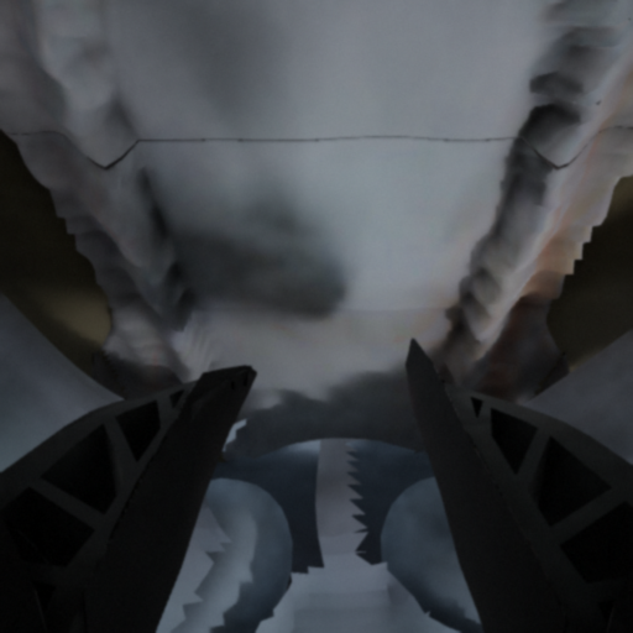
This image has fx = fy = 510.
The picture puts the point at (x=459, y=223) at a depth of 120 millimeters.
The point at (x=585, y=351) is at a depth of 180 millimeters.
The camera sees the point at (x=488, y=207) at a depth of 116 millimeters.
